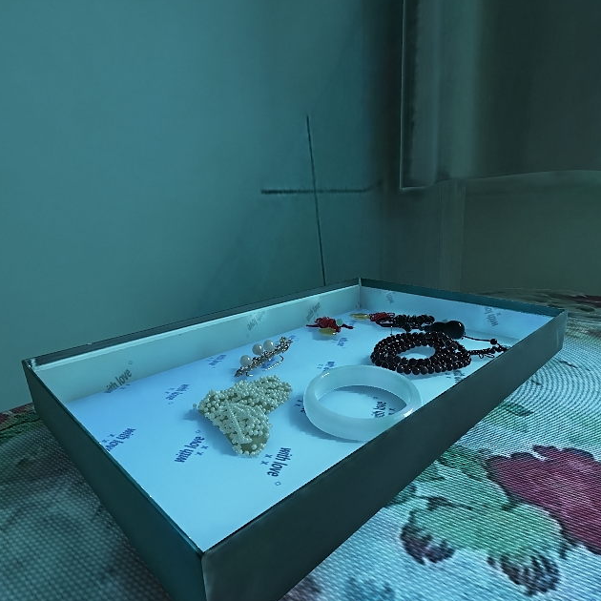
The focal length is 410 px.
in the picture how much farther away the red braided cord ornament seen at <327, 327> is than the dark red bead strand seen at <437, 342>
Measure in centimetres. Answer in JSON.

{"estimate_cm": 5.6}

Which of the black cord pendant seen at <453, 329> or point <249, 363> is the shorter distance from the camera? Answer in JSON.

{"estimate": "point <249, 363>"}

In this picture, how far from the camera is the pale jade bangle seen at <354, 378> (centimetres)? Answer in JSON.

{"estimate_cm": 27.9}

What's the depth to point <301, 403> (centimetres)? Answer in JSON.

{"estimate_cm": 26.3}

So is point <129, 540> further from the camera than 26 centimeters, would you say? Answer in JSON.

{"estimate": false}

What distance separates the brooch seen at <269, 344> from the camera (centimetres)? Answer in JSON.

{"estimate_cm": 31.3}

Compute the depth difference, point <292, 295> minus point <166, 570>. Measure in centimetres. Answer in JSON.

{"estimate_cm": 27.8}

